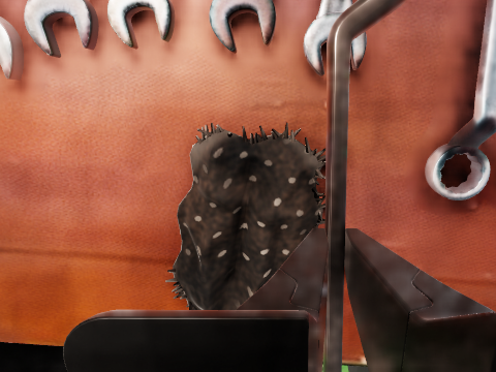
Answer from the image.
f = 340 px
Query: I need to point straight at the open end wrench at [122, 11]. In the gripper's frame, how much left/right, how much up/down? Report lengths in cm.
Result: 8.6 cm left / 7.6 cm up
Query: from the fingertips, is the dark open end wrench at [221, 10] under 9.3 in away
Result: Yes
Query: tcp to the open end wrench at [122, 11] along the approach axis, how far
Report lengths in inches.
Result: 2.4 in
